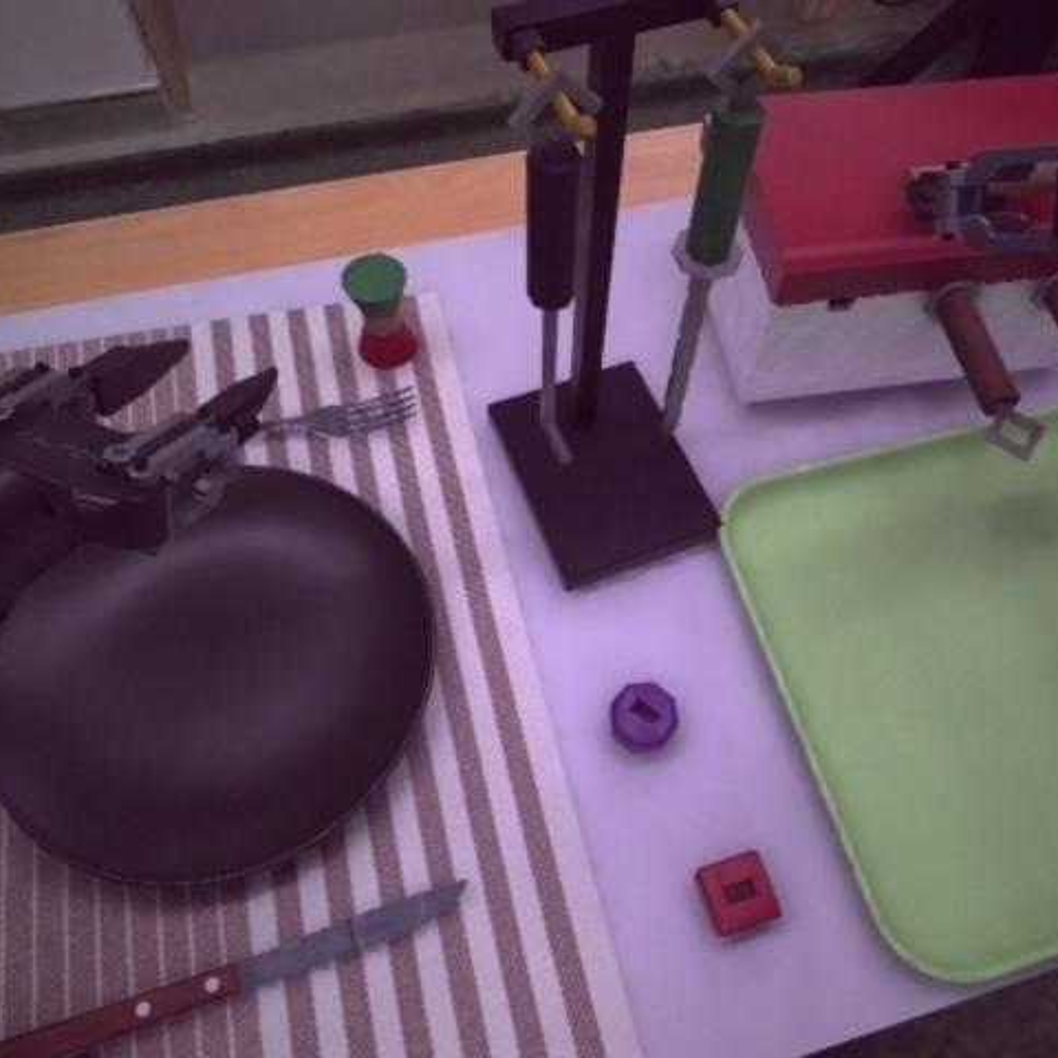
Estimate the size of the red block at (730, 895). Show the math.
Physical size: about 3.2 cm
Edges: (703, 906), (770, 881)
Apparent size = sqrt((770 - 703)^2 + (906 - 881)^2) = 72 px
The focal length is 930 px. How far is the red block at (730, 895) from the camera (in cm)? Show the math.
Depth = focal length * physical size / apparent size = 930 * 3.2 / 72 = 41.3 cm
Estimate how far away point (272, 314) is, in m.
0.568
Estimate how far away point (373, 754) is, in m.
0.426
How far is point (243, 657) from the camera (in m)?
0.457
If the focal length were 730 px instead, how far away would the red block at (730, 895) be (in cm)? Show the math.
Depth = focal length * physical size / apparent size = 730 * 3.2 / 72 = 32.4 cm
